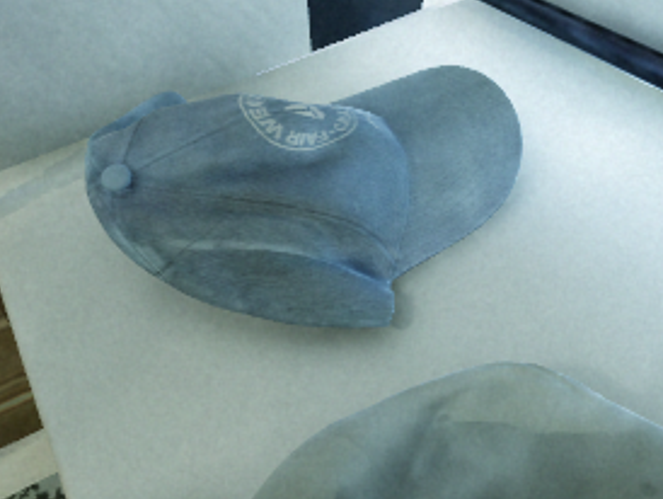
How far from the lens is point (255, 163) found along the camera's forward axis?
289 millimetres

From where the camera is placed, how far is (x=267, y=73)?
0.481 meters

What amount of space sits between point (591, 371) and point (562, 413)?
0.088m

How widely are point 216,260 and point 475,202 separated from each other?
15.2cm

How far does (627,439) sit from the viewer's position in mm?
172

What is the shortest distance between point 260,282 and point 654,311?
0.629 feet

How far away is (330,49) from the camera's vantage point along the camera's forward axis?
50.3 cm

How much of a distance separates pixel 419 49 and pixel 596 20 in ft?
0.443

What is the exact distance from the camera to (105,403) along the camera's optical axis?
0.845 feet

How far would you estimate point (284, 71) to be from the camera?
1.582 ft

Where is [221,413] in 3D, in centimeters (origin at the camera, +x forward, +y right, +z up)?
(25.1, -5.2, -7.7)

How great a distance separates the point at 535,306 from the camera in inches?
11.39

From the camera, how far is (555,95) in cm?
43.0

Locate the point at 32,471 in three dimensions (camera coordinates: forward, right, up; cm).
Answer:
(40.9, -23.7, -17.5)
